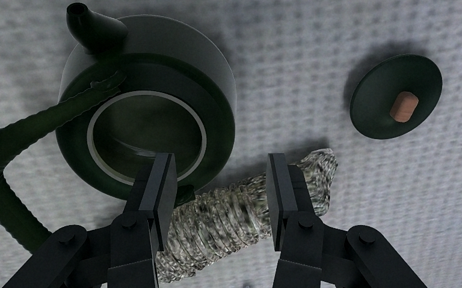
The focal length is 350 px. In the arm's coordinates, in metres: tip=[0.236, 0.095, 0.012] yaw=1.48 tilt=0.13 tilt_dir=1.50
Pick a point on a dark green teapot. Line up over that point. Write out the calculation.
Dark green teapot: at (131, 91)
Spot straight below the gripper: (214, 142)
Error right in the picture ~ -0.036 m
Error up in the picture ~ 0.031 m
Picture right, in the arm's axes = (cos(yaw), sin(yaw)) = (cos(1.48), sin(1.48)) = (0.091, 0.996)
Picture up, in the arm's axes = (-sin(yaw), cos(yaw)) = (-0.996, 0.091)
Move = error right * picture right + error up * picture up = -0.036 * (0.091, 0.996) + 0.031 * (-0.996, 0.091) = (-0.034, -0.033) m
New position = tip + move = (0.236, 0.095) + (-0.034, -0.033) = (0.202, 0.062) m
Length of the move = sqrt((-0.034)**2 + (-0.033)**2) = 0.047 m
Lined up before moving (within 0.02 m)? 0.047 >= 0.02, so no
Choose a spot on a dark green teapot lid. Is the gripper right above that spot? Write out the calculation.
Dark green teapot lid: at (410, 98)
Spot straight below the gripper: (214, 142)
Error right in the picture ~ 0.121 m
Error up in the picture ~ 0.002 m
Picture right, in the arm's axes = (cos(yaw), sin(yaw)) = (cos(1.48), sin(1.48)) = (0.091, 0.996)
Picture up, in the arm's axes = (-sin(yaw), cos(yaw)) = (-0.996, 0.091)
Move = error right * picture right + error up * picture up = 0.121 * (0.091, 0.996) + 0.002 * (-0.996, 0.091) = (0.009, 0.121) m
New position = tip + move = (0.236, 0.095) + (0.009, 0.121) = (0.245, 0.216) m
Length of the move = sqrt(0.009**2 + 0.121**2) = 0.121 m
Lined up (within 0.02 m)? 0.121 >= 0.02, so no
